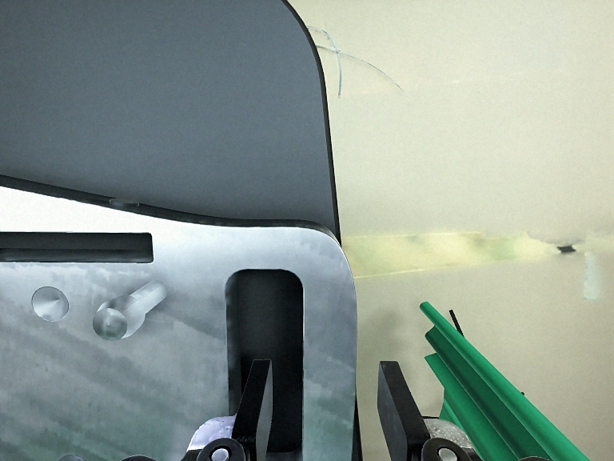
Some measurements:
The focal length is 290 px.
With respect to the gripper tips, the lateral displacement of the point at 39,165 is 115 mm to the left.
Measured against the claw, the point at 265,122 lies left.
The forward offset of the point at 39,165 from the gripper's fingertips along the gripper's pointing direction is 13 mm.
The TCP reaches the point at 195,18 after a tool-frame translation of 49 mm to the left, 140 mm up and 14 mm forward.
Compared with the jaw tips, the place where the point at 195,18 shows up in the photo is higher.
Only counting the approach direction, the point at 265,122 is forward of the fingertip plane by 13 mm.
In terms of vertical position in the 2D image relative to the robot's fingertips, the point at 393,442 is further down.
